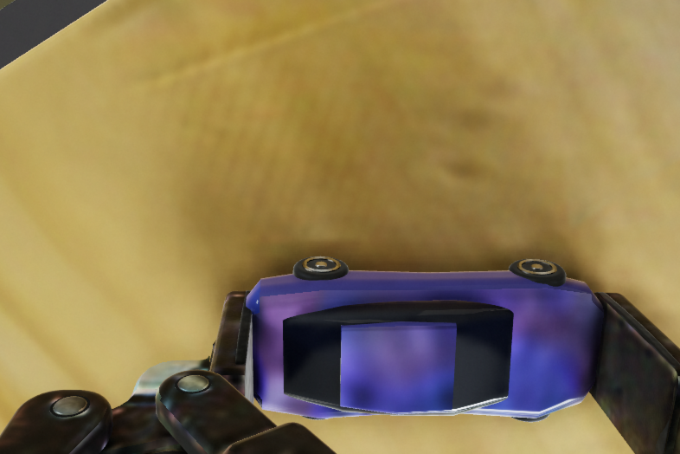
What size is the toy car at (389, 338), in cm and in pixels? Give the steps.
Real size ~ 7.3 cm
Edges: (252, 337), (600, 340)
Size in the image = sqrt((600 - 252)**2 + (340 - 337)**2) = 348 px
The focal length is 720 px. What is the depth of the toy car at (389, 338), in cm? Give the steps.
Distance from the camera = focal length * real size / size in the image = 720 * 7.3 / 348 = 15.1 cm
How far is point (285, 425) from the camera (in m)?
0.098
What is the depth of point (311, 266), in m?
0.151
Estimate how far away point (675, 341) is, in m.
0.168
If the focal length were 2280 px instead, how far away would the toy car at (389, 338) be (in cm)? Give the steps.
Distance from the camera = focal length * real size / size in the image = 2280 * 7.3 / 348 = 47.8 cm
